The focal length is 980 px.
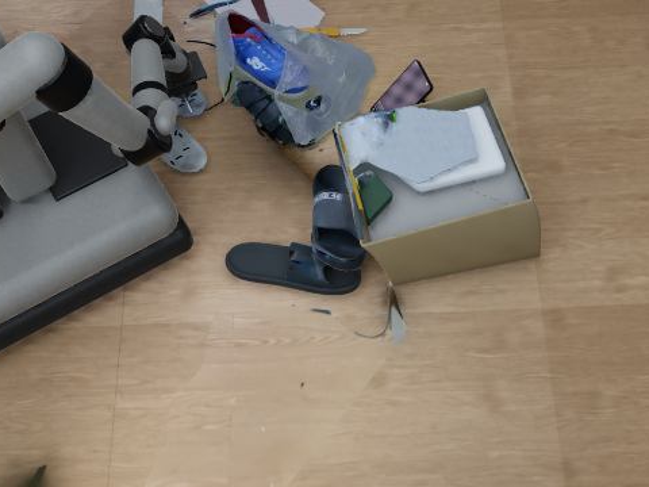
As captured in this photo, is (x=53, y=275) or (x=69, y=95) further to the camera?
(x=53, y=275)

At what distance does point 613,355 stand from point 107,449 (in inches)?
37.29

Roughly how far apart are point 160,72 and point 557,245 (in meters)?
0.84

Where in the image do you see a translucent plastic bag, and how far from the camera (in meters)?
(334, 76), 2.123 meters

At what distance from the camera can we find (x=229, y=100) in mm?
2149

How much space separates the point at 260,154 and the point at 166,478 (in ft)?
2.31

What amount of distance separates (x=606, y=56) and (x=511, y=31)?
217 mm

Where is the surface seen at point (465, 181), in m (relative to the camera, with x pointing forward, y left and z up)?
(1.818, -0.264, 0.115)

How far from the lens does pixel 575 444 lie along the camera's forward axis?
5.692 feet

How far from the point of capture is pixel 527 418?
1.76 metres

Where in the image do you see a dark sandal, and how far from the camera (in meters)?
[302, 268], 1.871 meters

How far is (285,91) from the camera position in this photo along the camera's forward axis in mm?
2108

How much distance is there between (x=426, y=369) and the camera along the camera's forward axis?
71.64 inches

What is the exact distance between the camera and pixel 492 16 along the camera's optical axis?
2.22 meters

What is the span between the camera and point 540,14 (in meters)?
2.22

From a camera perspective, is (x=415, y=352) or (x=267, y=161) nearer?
(x=415, y=352)

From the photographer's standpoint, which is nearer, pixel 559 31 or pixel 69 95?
pixel 69 95

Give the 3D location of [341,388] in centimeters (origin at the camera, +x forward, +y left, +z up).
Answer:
(181.2, -3.1, -26.9)

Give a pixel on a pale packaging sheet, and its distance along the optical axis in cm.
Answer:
(431,142), 182.3 cm

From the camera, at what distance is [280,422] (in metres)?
1.79
